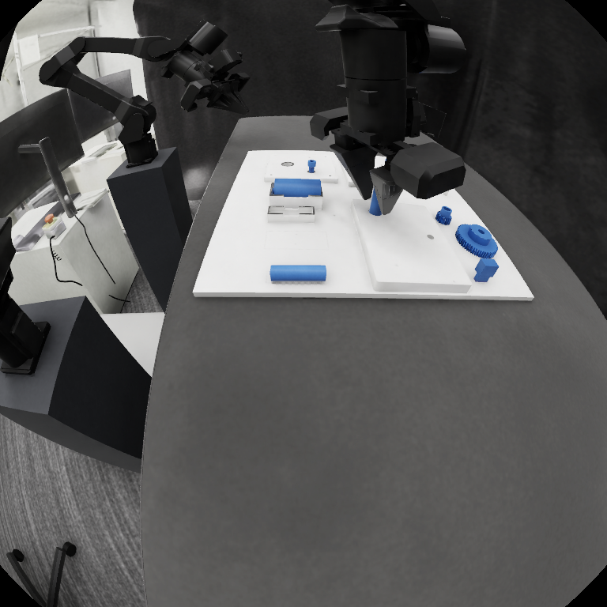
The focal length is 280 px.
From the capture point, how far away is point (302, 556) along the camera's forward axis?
116 millimetres

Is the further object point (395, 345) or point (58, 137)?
point (58, 137)

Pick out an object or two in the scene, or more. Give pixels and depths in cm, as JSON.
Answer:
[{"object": "blue rod", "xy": [300, 276], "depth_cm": 24.2}, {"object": "emergency stop button", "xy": [54, 223], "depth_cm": 66.8}, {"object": "monitor", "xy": [23, 172], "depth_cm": 61.4}, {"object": "large blue gear", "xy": [471, 238], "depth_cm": 30.0}, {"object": "large blue cylinder", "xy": [299, 189], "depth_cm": 31.9}]

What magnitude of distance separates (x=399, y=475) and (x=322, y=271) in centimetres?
17.5

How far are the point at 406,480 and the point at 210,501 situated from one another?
0.128 meters

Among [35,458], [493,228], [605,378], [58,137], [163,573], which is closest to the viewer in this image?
[163,573]

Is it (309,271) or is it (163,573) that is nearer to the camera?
(163,573)

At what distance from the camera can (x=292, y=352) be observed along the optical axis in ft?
0.695

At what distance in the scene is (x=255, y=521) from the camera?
0.429ft

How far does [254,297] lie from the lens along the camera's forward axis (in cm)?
24.6

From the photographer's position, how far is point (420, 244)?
277 millimetres

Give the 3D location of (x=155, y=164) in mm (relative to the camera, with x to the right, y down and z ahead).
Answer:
(-318, -298, 482)

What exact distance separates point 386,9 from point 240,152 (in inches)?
16.34

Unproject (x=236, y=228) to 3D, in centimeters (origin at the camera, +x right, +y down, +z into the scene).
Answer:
(-7.7, -8.6, 30.5)

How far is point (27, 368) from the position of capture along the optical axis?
0.169m

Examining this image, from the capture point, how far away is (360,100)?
0.614 feet

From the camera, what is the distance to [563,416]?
16.5 cm

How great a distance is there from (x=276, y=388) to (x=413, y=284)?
6.00 inches
